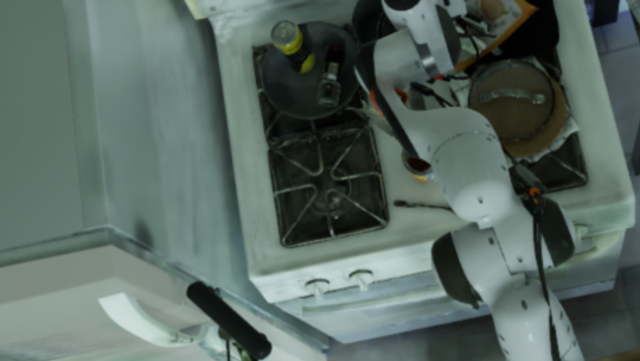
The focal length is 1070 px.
> Could you estimate how far the stove grate at pixel 573,169 is from the camera?
(A) 8.31 m (B) 2.00 m (C) 0.98 m (D) 4.08 m
(B) 2.00 m
> Depth-wise, point 272,258 or point 65,183: which comes first?
(A) point 272,258 (B) point 65,183
(B) point 65,183
> Distance between the stove grate at pixel 573,169 and the glass lid at pixel 520,116 please
(A) 0.14 m (B) 0.25 m
(A) 0.14 m
> Say the depth of the glass lid at pixel 520,116.
(A) 2.02 m (B) 4.26 m (C) 8.99 m
(A) 2.02 m
> In the actual world, point 272,258 is how far from point 260,177?
(A) 0.25 m (B) 0.12 m (C) 0.37 m (D) 0.17 m
(D) 0.17 m
> How much greater is the camera distance to point 260,177 than to point 59,83?
(A) 0.57 m (B) 0.27 m (C) 1.20 m (D) 0.13 m
(A) 0.57 m
